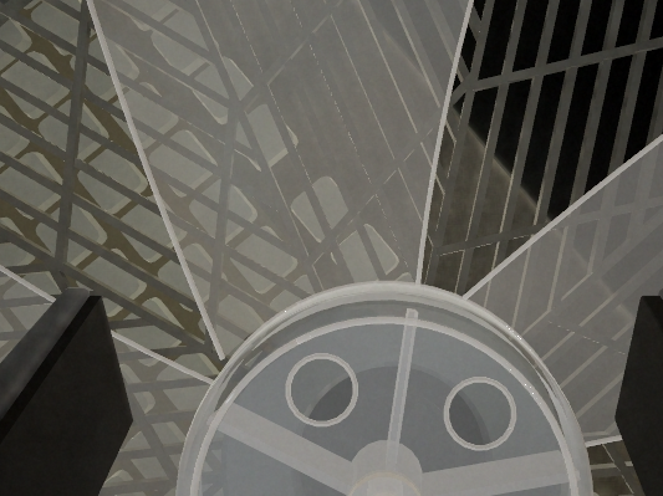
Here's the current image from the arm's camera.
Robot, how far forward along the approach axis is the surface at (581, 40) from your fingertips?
3.8 inches
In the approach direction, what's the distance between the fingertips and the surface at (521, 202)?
3.4 inches
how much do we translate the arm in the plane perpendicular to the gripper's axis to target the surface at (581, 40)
2.2 inches to the right and 1.4 inches up
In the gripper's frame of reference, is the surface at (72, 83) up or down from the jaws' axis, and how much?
1.0 inches up
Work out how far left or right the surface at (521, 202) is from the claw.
1.6 inches to the right
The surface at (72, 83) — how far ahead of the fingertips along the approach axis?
3.5 inches
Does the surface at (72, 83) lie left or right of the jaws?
left
